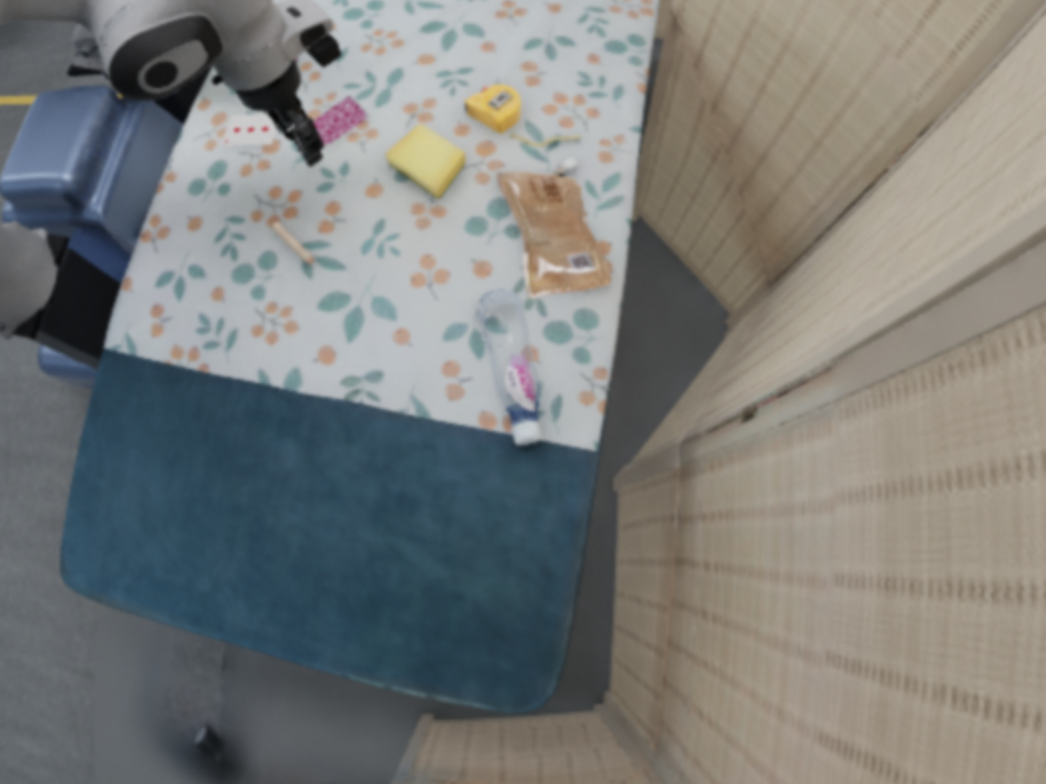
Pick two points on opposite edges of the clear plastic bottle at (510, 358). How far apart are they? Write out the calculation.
True size ≈ 16.0 cm
Endpoints: (495, 291), (526, 422)
Apparent size = √((526 - 495)² + (422 - 291)²) = 135 px
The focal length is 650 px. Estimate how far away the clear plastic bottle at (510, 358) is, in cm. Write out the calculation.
Distance from the camera = focal length × true size / apparent size = 650 × 16.0 / 135 = 77.0 cm
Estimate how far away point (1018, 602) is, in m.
0.25
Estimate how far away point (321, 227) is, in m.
0.84
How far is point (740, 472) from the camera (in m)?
0.69
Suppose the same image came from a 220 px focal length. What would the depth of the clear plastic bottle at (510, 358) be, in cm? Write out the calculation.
Distance from the camera = focal length × true size / apparent size = 220 × 16.0 / 135 = 26.1 cm
